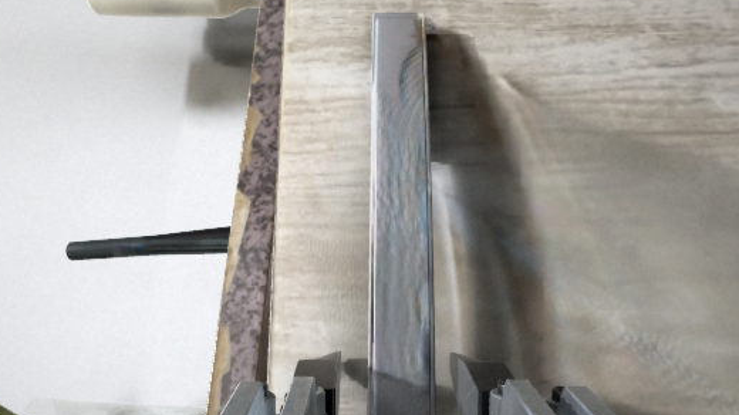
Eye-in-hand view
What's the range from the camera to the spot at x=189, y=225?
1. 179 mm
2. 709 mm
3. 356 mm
2. 709 mm
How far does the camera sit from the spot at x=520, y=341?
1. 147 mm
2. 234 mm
2. 234 mm
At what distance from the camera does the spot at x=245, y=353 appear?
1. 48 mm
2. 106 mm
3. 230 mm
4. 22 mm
3. 230 mm
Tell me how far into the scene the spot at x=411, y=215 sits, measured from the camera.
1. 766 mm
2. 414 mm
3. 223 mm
3. 223 mm
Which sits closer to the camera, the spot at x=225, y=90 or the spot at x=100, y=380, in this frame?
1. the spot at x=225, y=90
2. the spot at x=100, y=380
2. the spot at x=100, y=380
